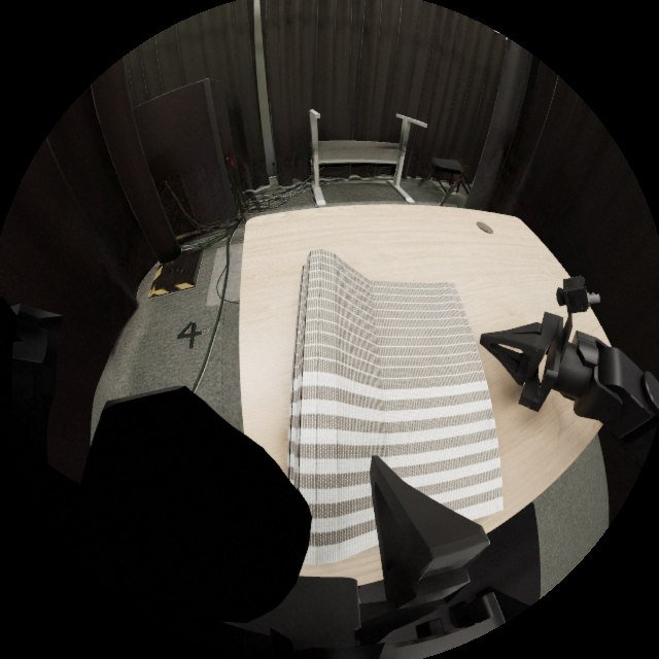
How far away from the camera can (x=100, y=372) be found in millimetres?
844

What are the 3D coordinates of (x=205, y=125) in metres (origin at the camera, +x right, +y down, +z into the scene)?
(-0.688, -1.133, 0.825)

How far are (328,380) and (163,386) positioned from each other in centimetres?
103.2

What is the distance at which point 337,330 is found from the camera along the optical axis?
21.5 centimetres

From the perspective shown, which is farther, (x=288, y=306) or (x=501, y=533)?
(x=501, y=533)

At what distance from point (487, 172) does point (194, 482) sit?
1949 millimetres

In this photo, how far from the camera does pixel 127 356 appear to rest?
3.032 ft

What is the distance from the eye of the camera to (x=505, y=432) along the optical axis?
0.708 ft

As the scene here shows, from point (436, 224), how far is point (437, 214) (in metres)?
0.053

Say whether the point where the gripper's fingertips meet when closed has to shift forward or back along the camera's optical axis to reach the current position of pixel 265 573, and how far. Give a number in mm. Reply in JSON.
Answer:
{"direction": "back", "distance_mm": 102}

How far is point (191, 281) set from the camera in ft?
3.875

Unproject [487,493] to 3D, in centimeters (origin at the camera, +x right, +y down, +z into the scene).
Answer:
(16.2, 16.8, 16.1)

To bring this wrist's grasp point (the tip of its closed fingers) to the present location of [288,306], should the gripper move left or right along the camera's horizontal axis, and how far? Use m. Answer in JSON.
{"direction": "left", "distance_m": 0.045}

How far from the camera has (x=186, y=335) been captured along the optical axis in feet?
3.288

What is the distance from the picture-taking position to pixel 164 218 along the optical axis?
3.503 ft

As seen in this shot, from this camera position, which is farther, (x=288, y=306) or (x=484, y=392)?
(x=288, y=306)

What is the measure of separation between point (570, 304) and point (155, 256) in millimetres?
1880

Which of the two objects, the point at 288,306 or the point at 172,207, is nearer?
the point at 288,306

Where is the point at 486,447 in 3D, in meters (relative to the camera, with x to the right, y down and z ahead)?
(0.165, 0.124, 0.188)

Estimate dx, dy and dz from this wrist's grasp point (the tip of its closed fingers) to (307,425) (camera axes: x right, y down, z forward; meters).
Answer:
(-0.007, -0.002, 0.050)

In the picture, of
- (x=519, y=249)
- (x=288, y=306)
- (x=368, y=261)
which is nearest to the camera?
(x=288, y=306)

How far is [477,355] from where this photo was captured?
9.63 inches

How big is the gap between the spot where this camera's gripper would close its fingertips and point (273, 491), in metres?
0.116

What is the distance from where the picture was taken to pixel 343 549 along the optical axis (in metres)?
0.119

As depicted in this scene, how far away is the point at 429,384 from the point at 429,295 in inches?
5.03

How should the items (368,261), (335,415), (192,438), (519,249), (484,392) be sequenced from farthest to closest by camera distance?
(519,249)
(368,261)
(484,392)
(335,415)
(192,438)

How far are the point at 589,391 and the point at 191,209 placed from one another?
1.858 metres
